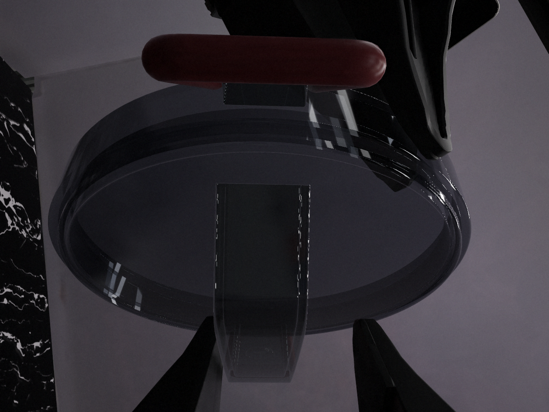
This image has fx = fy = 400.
Which direction and how far sideways to align the fingertips with point (432, 40)? Roughly is fine. Answer in a sentence. -> The left-right offset of point (432, 40) with respect to the end effector is 5 centimeters to the right.
How do I reposition the tool tip sideways and up or down so it's aimed at point (444, 25)? Roughly is fine. Answer in a sentence. -> For the TCP to aim directly at point (444, 25), the required in-plane correction is 5 centimeters to the right and 11 centimeters up.
What distance lies between point (419, 43) and the tips of the gripper? Roughly is fine. Answer in a sentence. -> Measured from the fingertips, point (419, 43) is 12 centimeters away.
How much more forward travel do the fingers need to be level with point (444, 25)? Roughly is fine. Answer in a sentence. -> Along where the gripper points, the separation between its tips and point (444, 25) is 1 centimeter.
Along the direction of approach, how far does point (432, 40) lie ahead of the tips? Roughly is fine. Answer in a sentence. -> Depth-wise, along the approach, point (432, 40) lies in front of the fingers by 1 centimeter.
